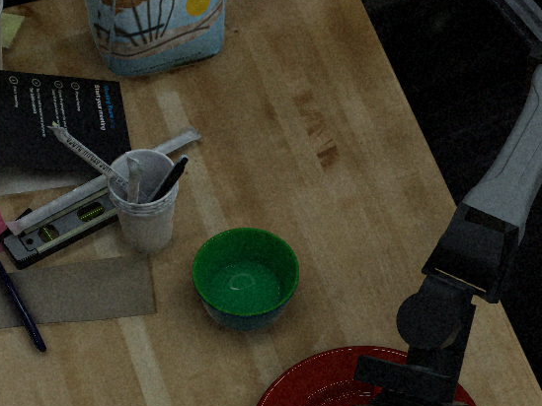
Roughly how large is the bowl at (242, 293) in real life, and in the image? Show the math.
True span ~ 11.9 cm
Edges: (219, 324), (266, 231)
Span in pixels = sqrt((266 - 219)**2 + (324 - 231)**2) = 104 px
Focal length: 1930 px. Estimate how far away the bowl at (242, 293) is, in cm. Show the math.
Depth = focal length * true span / span in pixels = 1930 * 11.9 / 104 = 220.8 cm
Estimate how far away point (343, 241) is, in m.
2.231
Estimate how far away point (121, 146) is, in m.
2.311
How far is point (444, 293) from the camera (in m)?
1.882
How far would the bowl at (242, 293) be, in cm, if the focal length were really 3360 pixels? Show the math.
Depth = focal length * true span / span in pixels = 3360 * 11.9 / 104 = 384.5 cm
